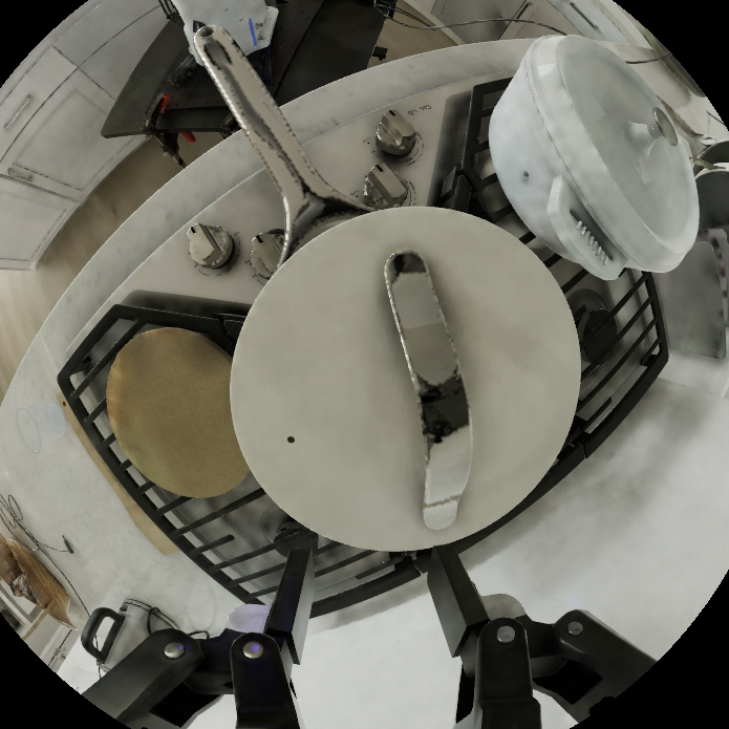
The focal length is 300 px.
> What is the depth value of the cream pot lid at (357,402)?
Approximately 14.3 cm.
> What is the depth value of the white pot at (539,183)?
Approximately 18.0 cm.
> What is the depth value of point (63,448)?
Approximately 29.1 cm.
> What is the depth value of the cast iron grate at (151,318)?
Approximately 23.5 cm.
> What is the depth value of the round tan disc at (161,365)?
Approximately 23.3 cm.
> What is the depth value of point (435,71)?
Approximately 24.9 cm.
